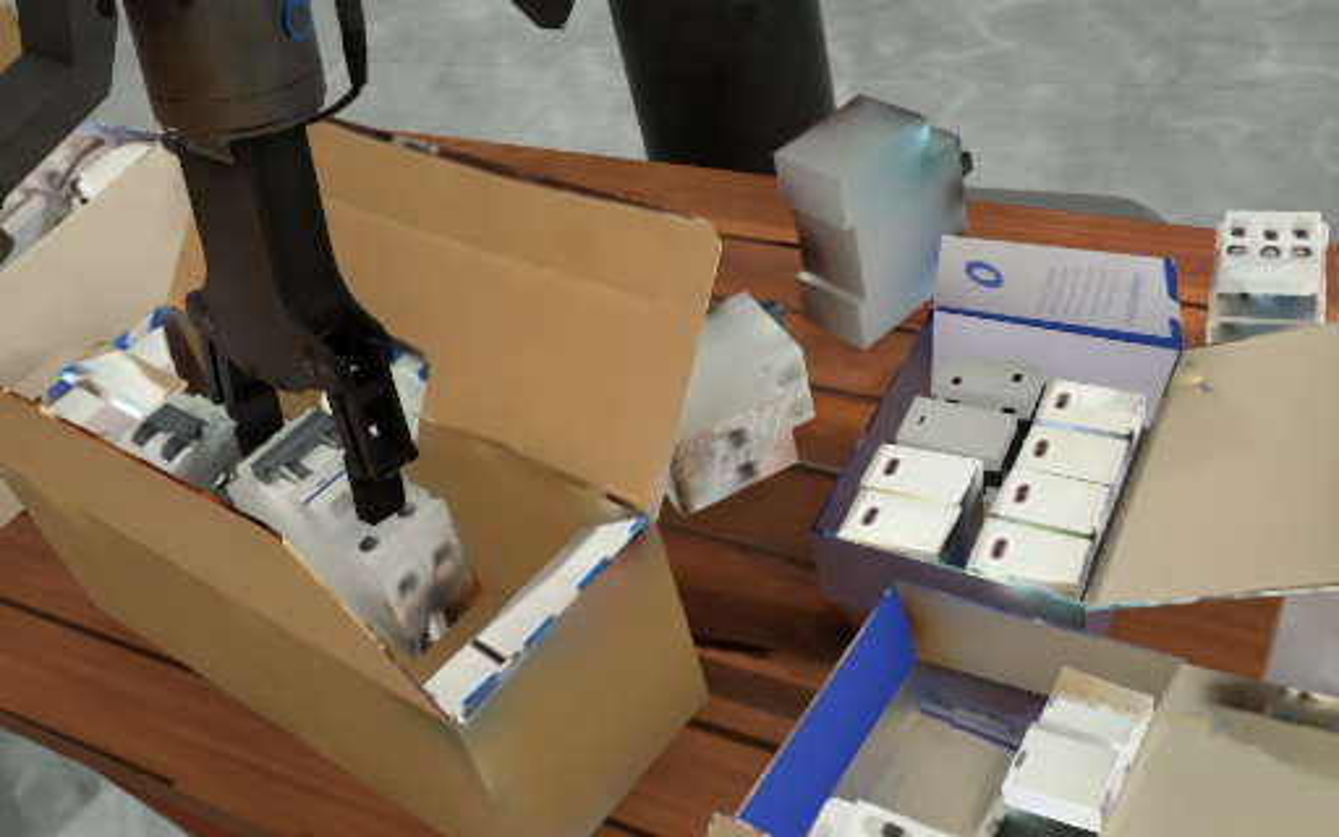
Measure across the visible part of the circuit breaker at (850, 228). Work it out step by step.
Actual size ≈ 10.9 cm
Edges: (802, 318), (913, 112)
Size in pixels = √((913 − 802)² + (318 − 112)²) = 234 px
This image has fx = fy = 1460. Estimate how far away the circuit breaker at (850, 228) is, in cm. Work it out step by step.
Distance = focal length × actual size / size in pixels = 1460 × 10.9 / 234 = 68.0 cm
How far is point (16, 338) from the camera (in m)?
0.677
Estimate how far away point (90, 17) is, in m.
0.427
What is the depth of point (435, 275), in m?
0.536
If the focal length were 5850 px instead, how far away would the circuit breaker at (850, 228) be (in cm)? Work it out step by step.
Distance = focal length × actual size / size in pixels = 5850 × 10.9 / 234 = 272.5 cm
